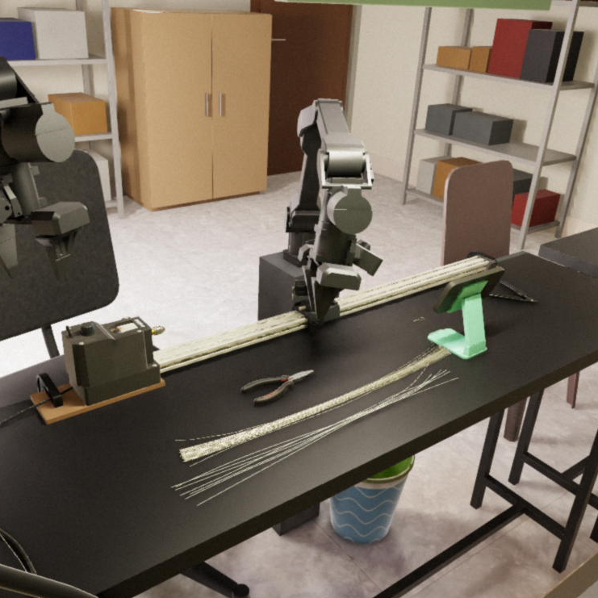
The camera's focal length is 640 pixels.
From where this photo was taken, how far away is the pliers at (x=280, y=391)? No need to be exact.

100 cm.

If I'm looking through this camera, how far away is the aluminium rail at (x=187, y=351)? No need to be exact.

106 cm.

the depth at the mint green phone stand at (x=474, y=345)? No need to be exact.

115 cm.

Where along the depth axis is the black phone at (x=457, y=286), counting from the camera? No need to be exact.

109 cm.

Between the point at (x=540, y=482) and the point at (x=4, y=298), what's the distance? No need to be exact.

168 cm.

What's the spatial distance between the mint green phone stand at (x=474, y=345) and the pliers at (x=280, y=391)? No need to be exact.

38 cm.

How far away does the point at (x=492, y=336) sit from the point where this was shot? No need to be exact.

123 cm.

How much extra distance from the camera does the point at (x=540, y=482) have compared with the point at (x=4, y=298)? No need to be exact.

48 cm.

